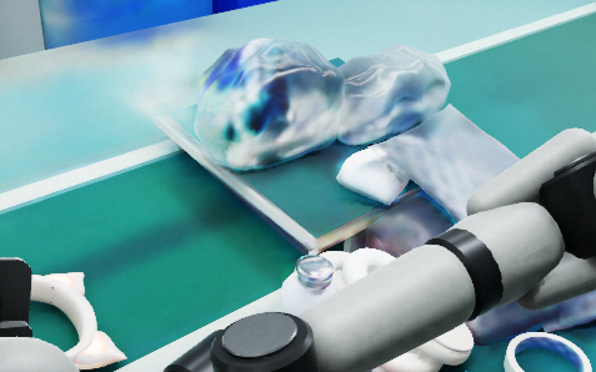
Need depth of point (73, 275) from the camera. A rough figure will do.
36 inches.

The white tape roll located at (544, 341) vs the small white packaging located at (385, 186), which is nearer the lens?
The white tape roll.

Which sits closer to the camera, the white cat ear headphones located at (76, 308) or point (168, 220), in this frame?
The white cat ear headphones located at (76, 308).

